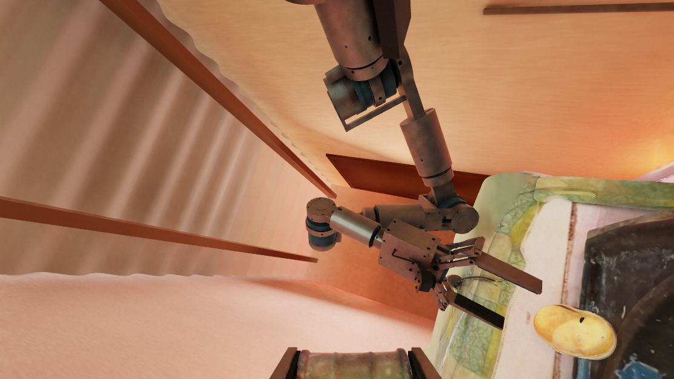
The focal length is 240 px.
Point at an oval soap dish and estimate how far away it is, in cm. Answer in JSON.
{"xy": [568, 336], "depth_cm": 36.9}
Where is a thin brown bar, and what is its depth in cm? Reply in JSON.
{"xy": [619, 9], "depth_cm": 65.8}
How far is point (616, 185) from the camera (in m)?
0.515
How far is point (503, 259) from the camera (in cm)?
54.4
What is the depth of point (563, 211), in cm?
54.0
